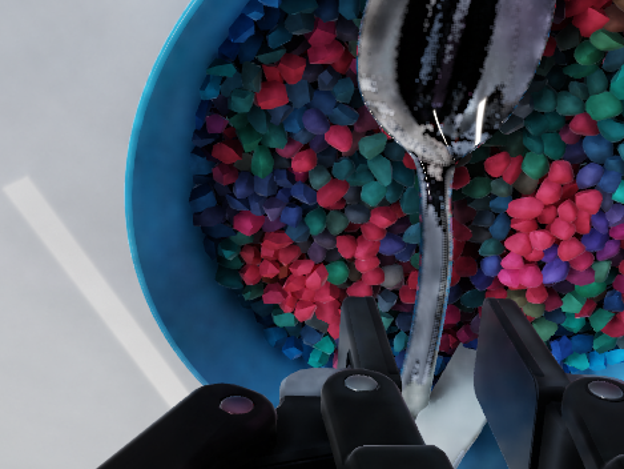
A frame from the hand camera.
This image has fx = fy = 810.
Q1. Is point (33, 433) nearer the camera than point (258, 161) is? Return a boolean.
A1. false

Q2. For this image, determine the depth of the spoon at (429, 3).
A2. 186 mm

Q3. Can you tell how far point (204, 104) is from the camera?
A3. 196 mm

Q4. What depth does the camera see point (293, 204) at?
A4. 213 mm

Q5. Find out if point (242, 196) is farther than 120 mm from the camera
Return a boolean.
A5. true

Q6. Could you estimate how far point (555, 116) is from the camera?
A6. 205 mm

